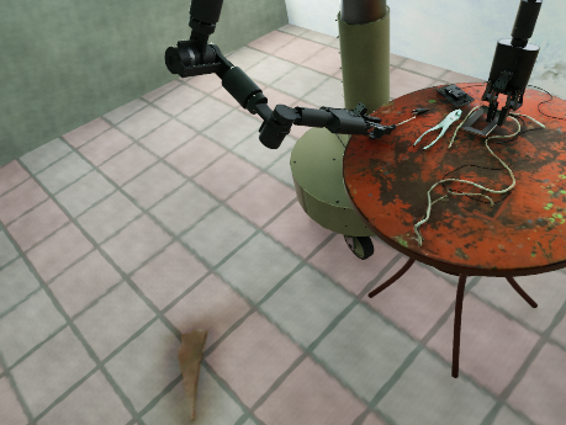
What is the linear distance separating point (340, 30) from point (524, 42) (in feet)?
1.67

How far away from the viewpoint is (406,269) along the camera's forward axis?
157.9 cm

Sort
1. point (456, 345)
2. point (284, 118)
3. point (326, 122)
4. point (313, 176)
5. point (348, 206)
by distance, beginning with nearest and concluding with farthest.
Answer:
point (284, 118)
point (326, 122)
point (456, 345)
point (348, 206)
point (313, 176)

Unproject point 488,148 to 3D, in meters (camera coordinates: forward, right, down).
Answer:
(1.176, 0.538, -0.169)

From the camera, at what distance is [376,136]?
122.3 cm

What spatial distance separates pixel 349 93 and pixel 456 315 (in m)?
0.80

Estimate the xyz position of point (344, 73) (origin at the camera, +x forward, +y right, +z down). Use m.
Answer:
(1.452, 0.200, -0.453)

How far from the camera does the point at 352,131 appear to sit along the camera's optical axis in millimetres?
1164

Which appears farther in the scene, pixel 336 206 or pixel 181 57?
pixel 336 206

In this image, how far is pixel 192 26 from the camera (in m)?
1.06

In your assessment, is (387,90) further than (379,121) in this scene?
Yes

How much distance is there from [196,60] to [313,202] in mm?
787

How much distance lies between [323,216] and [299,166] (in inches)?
9.35

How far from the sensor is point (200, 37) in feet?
3.59

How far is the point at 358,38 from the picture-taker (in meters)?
1.32

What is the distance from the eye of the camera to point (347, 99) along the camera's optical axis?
1521mm

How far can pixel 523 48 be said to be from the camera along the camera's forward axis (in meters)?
1.07
